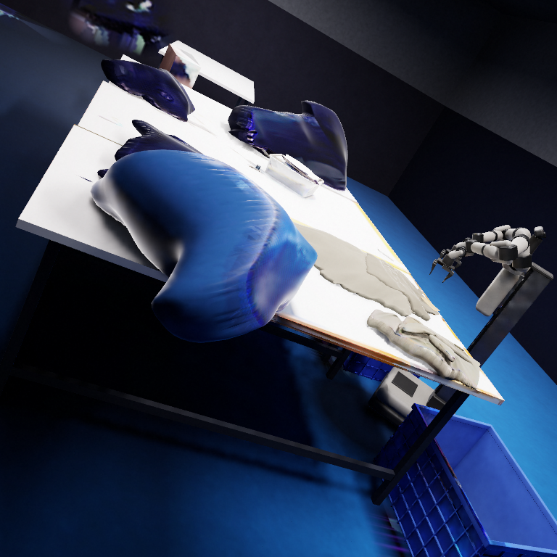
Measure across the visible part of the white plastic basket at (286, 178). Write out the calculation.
Real size ~ 37.6 cm
Opposite edges: (269, 161), (316, 190)
Size in the image = sqrt((316 - 269)**2 + (190 - 161)**2) = 55 px
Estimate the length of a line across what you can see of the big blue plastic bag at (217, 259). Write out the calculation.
Real size ~ 70.3 cm
Opposite edges: (136, 152), (266, 324)
Size in the image = sqrt((266 - 136)**2 + (324 - 152)**2) = 216 px
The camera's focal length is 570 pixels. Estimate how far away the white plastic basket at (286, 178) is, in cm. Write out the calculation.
Distance = focal length * real size / size in the image = 570 * 37.6 / 55 = 389.7 cm
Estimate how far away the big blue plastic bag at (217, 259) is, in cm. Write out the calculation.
Distance = focal length * real size / size in the image = 570 * 70.3 / 216 = 185.5 cm
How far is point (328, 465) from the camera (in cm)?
280.4
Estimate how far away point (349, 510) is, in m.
2.600
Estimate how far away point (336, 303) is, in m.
2.400
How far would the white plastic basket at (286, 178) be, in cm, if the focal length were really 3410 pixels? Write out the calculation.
Distance = focal length * real size / size in the image = 3410 * 37.6 / 55 = 2331.2 cm
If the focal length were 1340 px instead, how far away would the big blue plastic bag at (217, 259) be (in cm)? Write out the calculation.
Distance = focal length * real size / size in the image = 1340 * 70.3 / 216 = 436.1 cm
